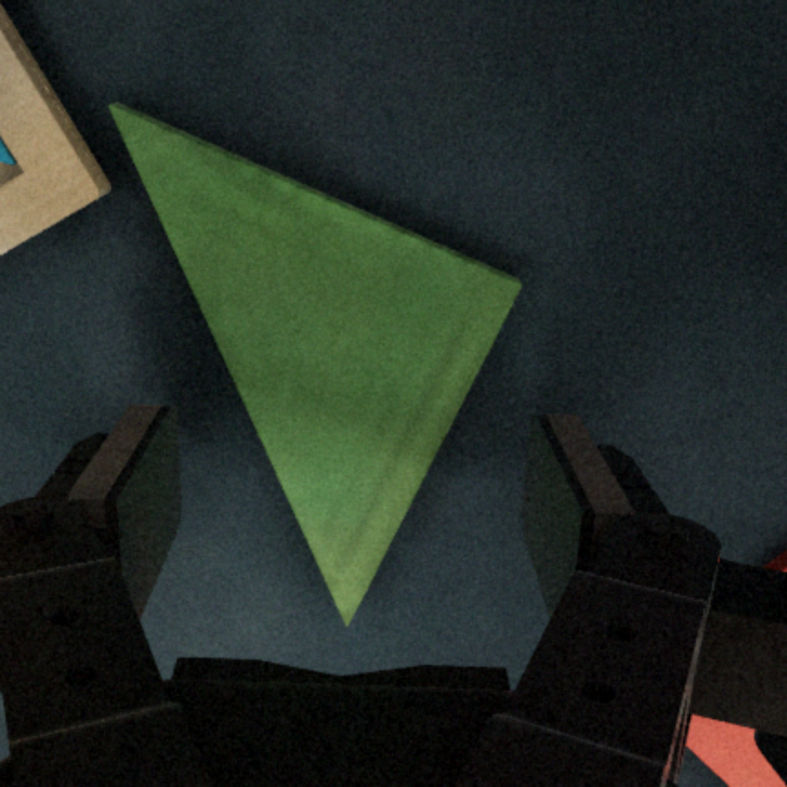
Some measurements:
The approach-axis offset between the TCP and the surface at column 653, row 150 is 0.015 metres.
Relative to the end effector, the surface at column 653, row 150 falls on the right.
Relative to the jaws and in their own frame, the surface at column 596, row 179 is 0.038 metres to the right, 0.045 metres up and 0.015 metres forward.
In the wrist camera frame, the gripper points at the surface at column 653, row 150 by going up.
